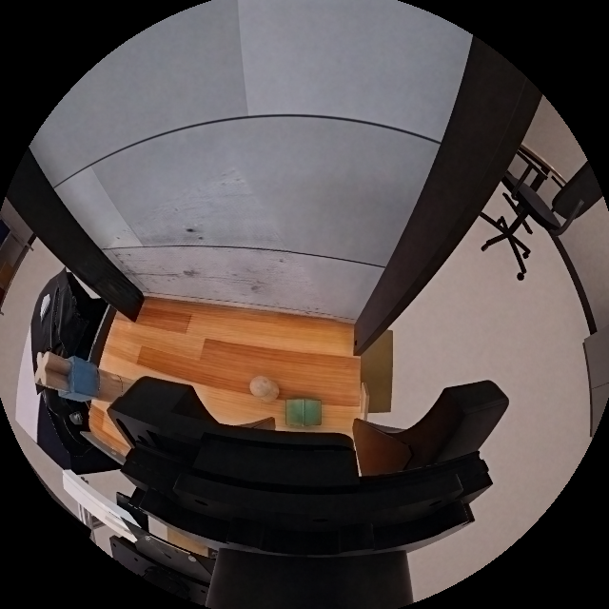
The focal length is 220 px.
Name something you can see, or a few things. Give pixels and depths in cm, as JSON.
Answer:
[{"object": "wooden plus-shaped block", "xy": [65, 364], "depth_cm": 8.8}, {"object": "blue block", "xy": [83, 371], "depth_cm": 10.5}, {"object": "plain wooden toy", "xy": [258, 383], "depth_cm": 18.4}, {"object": "wooden cylinder", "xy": [108, 390], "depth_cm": 12.6}, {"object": "green triangular block", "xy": [306, 408], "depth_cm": 21.3}]

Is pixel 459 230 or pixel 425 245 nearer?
pixel 459 230

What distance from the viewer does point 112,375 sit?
0.14m

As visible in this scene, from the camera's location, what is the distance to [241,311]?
11.11 inches

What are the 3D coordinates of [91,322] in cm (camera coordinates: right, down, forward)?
(-47.0, 3.9, 32.1)

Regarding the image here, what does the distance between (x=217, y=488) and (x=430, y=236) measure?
12.0cm

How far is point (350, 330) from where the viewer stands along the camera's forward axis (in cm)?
27.2

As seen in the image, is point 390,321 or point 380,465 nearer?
point 380,465

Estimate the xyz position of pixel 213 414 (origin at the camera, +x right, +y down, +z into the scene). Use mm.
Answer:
(-107, 129, 221)

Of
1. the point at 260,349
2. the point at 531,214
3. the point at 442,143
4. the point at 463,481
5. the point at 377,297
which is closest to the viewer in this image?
the point at 463,481

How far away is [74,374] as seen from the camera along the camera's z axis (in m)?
0.09

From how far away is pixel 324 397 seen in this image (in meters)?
0.23

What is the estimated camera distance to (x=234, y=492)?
24 mm

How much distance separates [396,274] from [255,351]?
0.613 feet

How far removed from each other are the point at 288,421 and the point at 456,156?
258 mm

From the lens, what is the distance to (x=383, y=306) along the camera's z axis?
0.16 m

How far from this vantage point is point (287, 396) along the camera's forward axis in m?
0.23

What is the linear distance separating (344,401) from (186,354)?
0.21 metres
